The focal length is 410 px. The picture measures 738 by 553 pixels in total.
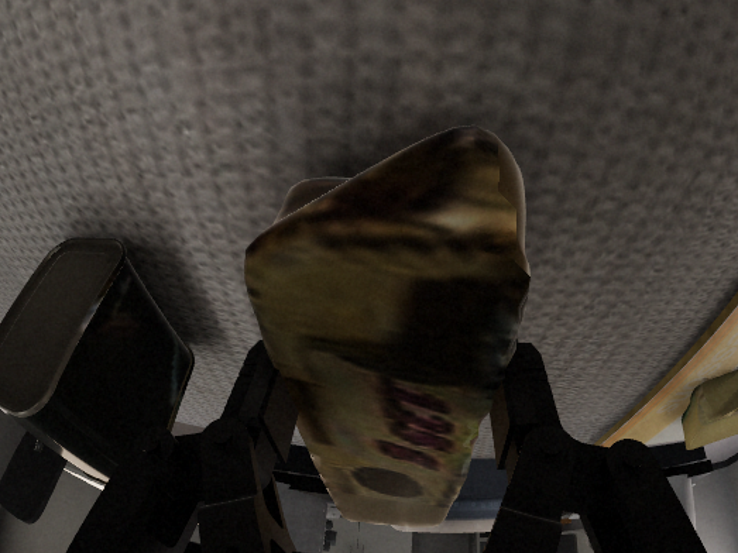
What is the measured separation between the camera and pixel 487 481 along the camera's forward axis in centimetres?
43.7

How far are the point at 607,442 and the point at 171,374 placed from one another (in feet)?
1.00

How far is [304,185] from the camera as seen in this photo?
10.5 centimetres

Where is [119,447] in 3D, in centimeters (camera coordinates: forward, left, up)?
(14.3, 11.0, -7.4)

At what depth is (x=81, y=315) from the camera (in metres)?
0.13

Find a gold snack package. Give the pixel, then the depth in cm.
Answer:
(432, 291), 8.0 cm

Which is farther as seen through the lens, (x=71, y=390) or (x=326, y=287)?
(x=71, y=390)

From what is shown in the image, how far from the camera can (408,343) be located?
91 mm

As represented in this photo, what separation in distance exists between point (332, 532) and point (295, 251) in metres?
0.54

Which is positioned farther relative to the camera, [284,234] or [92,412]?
[92,412]

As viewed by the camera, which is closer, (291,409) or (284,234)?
(284,234)

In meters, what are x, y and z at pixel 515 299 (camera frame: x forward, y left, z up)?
(0.076, -0.029, -0.005)

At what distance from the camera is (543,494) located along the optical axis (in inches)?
2.63

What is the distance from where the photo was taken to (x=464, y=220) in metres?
0.07

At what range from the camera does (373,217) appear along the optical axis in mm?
75

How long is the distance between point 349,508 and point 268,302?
0.14m

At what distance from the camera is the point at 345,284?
0.08 metres

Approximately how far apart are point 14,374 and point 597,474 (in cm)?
19.0
